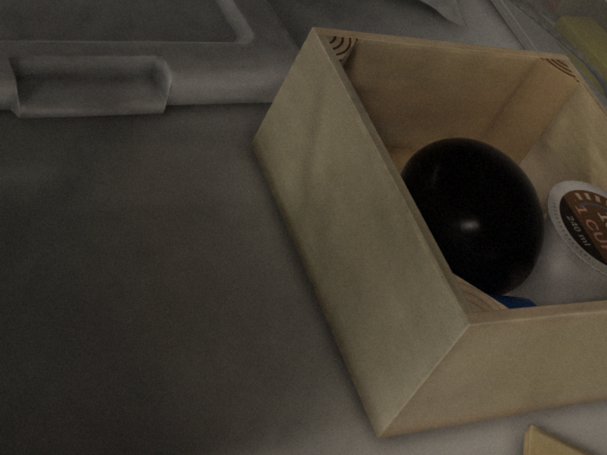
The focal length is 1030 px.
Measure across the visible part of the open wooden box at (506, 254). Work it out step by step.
Actual span: about 14.9 cm
Edge pixels: (414, 37), (571, 405)
Span in the image = sqrt((571 - 414)^2 + (405 - 37)^2) = 400 px
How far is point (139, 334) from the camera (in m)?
0.320
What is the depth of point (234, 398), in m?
0.318
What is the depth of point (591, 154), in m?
0.430
